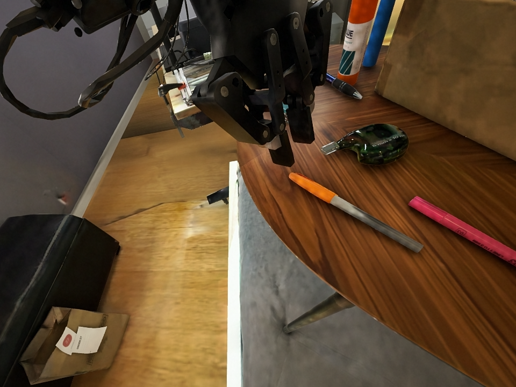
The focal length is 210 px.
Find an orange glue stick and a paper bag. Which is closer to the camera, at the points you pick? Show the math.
Orange glue stick: at (356, 51), depth ≈ 27.1 cm
Paper bag: at (57, 349), depth ≈ 78.7 cm
Depths: 27.1 < 78.7
Closer to the camera: orange glue stick
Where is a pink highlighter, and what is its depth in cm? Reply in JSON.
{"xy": [492, 243], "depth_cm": 15.6}
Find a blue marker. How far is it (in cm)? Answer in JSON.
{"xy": [378, 29], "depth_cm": 28.3}
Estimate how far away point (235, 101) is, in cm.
13.0
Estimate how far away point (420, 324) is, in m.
0.15
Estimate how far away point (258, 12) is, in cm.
12.6
